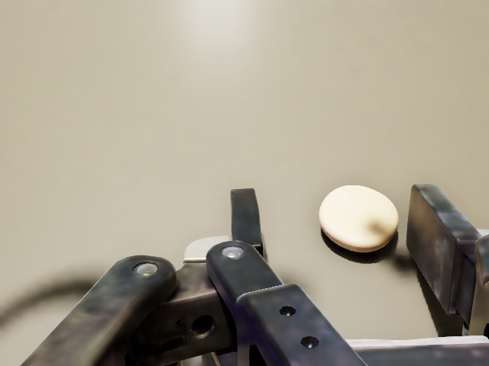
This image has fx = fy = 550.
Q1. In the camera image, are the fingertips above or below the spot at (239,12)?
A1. below

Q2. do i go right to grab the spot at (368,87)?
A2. yes

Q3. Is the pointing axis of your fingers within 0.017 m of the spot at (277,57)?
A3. no

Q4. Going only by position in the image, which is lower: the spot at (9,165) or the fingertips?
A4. the fingertips

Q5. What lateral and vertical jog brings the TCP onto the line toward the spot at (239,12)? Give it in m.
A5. left 0.025 m / up 0.051 m

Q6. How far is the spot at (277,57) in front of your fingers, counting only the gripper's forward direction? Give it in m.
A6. approximately 0.085 m

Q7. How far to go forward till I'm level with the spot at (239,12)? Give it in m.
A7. approximately 0.116 m

